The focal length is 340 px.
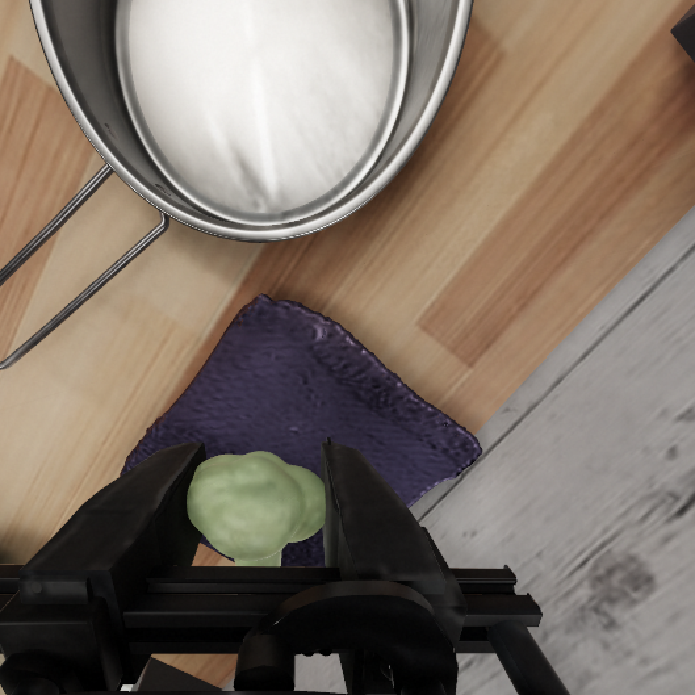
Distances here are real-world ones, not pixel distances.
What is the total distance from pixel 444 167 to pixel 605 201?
0.056 metres

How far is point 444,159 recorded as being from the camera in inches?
5.10

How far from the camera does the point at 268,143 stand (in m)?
0.118

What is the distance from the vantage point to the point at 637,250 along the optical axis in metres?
0.145

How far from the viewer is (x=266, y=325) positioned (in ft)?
0.391

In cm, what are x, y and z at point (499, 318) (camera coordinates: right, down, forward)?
(5.4, -0.7, 14.2)

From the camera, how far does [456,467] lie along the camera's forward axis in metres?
0.139

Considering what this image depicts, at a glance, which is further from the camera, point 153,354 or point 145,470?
point 153,354

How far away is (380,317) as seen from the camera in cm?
13.5

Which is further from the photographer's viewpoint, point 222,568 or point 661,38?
point 661,38

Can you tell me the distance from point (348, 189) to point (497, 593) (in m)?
0.118

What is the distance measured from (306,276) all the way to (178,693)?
0.117 m

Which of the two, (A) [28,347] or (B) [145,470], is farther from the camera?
(A) [28,347]

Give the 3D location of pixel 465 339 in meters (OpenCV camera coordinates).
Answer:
(0.043, 0.000, 0.141)

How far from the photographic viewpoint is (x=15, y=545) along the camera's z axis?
12.5 centimetres

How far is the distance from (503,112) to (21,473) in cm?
22.7

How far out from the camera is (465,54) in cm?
12.6
